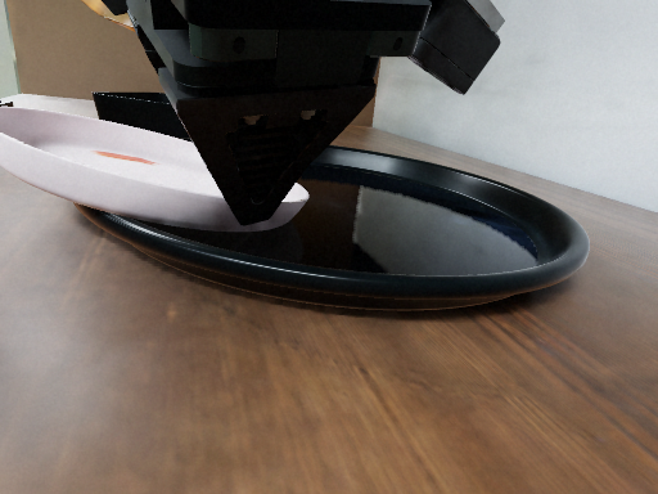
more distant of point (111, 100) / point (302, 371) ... Point (111, 100).
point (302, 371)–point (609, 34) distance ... 24.8 inches.
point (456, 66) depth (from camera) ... 6.1 inches.
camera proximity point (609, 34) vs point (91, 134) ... Point (91, 134).
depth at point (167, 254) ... 6.5 inches.
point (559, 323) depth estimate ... 7.5 inches.
